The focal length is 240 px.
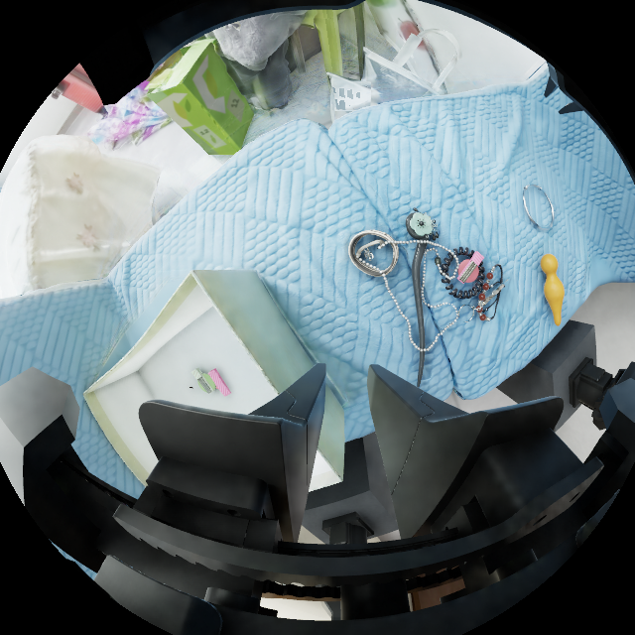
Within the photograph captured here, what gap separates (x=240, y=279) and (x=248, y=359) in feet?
0.329

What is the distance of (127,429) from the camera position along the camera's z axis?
0.215 m

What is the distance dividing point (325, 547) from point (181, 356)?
295mm

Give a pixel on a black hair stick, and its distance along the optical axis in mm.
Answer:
(415, 277), 216 mm

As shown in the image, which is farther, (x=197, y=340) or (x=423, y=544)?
(x=197, y=340)

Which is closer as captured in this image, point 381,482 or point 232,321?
point 232,321

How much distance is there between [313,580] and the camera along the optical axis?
1.9 centimetres

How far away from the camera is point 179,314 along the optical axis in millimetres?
169

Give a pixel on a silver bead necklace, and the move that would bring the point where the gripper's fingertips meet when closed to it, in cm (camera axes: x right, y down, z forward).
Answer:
(383, 244), offset (4.6, -9.1, 9.6)

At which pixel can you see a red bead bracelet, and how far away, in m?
(487,287), 0.208 m

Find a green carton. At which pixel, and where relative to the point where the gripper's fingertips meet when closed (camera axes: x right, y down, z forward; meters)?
(211,99), offset (-0.266, -0.546, 0.258)

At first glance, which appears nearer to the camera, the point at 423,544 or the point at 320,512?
the point at 423,544

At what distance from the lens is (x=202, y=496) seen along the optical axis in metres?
0.030

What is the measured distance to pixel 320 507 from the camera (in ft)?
0.930

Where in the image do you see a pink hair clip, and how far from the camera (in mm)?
(467, 267), 208 mm

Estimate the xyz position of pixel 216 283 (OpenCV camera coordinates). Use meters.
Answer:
(-0.068, -0.023, 0.151)

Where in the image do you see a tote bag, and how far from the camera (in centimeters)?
[388, 88], 34.6 centimeters

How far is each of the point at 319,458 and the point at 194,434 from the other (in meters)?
0.187

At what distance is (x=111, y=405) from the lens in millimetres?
211

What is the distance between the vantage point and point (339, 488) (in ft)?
0.998

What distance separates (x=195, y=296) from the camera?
0.168 meters

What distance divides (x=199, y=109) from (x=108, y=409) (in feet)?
2.022

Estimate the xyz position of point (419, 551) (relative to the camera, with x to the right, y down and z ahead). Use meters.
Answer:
(0.014, 0.032, 0.020)
